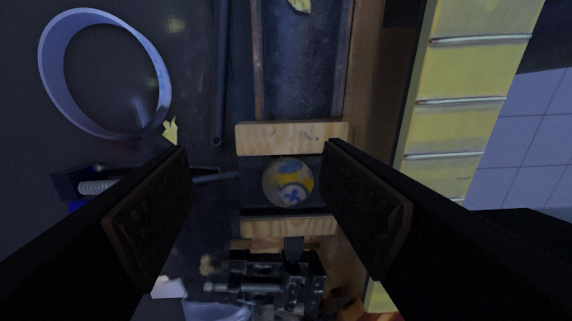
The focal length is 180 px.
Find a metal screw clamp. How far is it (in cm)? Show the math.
Pixel: (257, 271)
Endpoints: (222, 265), (324, 285)
Apparent span = √((324 − 222)² + (285 − 265)²) = 104 px
Actual span ≈ 11.1 cm
Distance = focal length × actual span ÷ apparent span = 180 × 11.1 ÷ 104 = 19.2 cm
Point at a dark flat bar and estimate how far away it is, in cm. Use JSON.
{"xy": [222, 48], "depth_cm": 15.5}
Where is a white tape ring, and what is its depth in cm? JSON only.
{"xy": [77, 21], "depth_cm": 14.9}
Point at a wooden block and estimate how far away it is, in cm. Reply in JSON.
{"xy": [324, 223], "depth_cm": 16.5}
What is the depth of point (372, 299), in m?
0.151
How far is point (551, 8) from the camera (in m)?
0.368
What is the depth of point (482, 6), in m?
0.082
